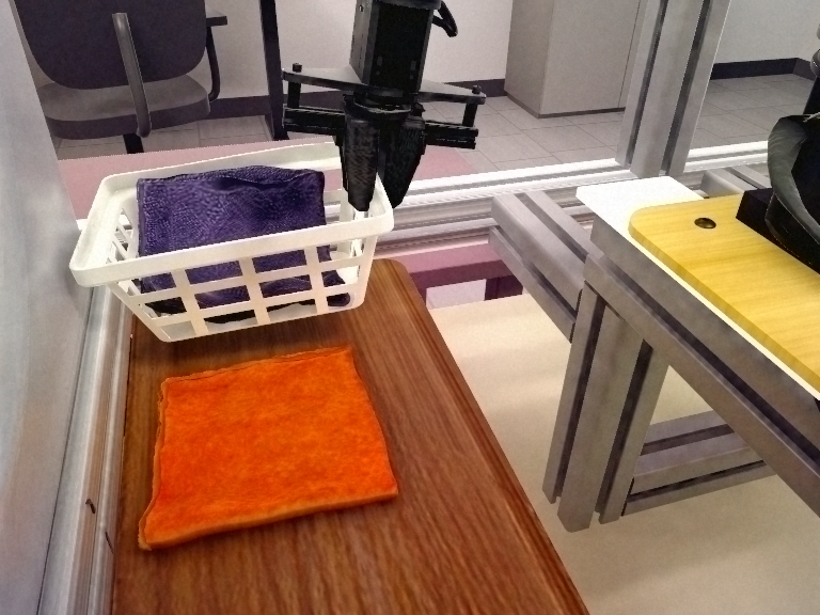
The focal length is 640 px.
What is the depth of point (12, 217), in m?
0.23
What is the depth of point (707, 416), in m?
0.45
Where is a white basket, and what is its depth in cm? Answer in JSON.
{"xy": [105, 217], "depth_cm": 33.4}
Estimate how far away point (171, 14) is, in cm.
174.5
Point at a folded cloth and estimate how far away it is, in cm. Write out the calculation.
Position in the image: (329, 440)
Opposite edges: (152, 466), (376, 417)
Apparent size = sqrt((376 - 152)^2 + (466 - 417)^2) = 229 px
True size: about 10.1 cm
Depth = focal length * true size / apparent size = 640 * 10.1 / 229 = 28.2 cm
